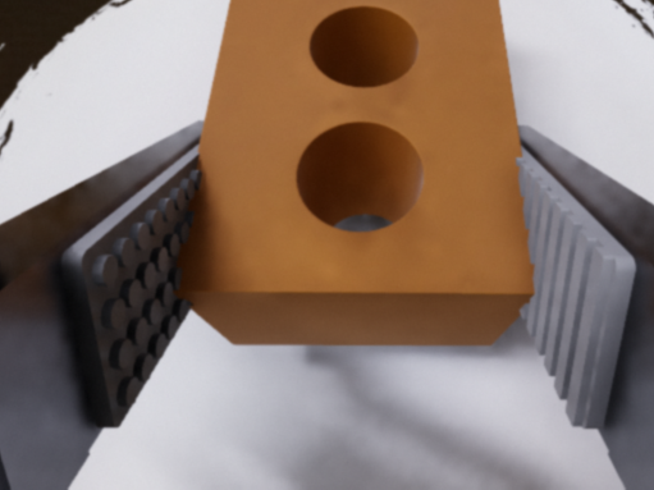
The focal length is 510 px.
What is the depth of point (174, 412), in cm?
11.5
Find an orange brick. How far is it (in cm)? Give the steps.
Position in the image: (346, 111)
Edges: (206, 113), (515, 113)
Size in pixels = 515 - 206 = 309 px
Real size ≈ 5.2 cm
Depth = focal length × real size / size in pixels = 510 × 5.2 / 309 = 8.6 cm
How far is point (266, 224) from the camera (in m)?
0.076
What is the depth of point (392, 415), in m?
0.116
